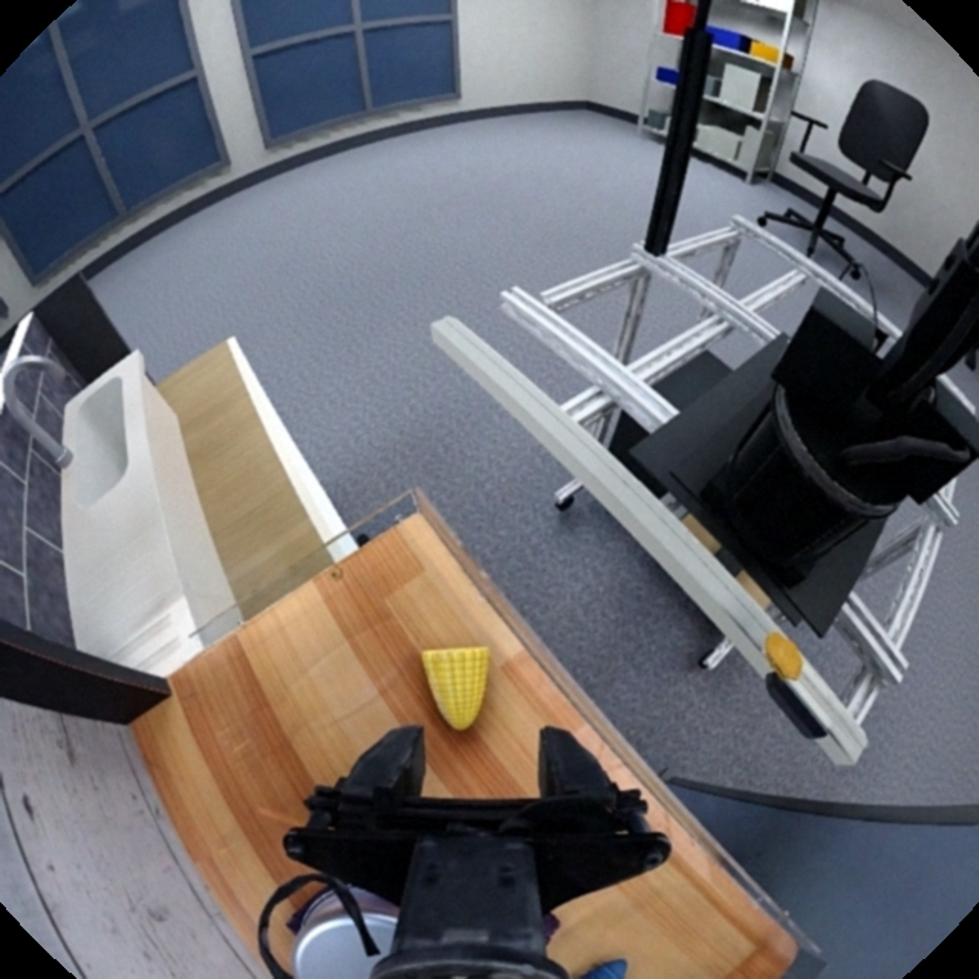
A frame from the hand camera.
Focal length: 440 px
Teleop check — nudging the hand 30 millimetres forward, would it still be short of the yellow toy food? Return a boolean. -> true
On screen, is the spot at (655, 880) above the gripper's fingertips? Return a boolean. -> false
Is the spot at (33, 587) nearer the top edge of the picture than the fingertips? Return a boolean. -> true
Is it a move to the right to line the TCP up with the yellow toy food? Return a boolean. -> false
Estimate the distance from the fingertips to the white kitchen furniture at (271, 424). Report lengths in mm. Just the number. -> 425
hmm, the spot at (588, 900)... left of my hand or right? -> right
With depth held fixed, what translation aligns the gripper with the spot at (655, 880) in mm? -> right 89 / down 102
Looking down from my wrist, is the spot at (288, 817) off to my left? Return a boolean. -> true
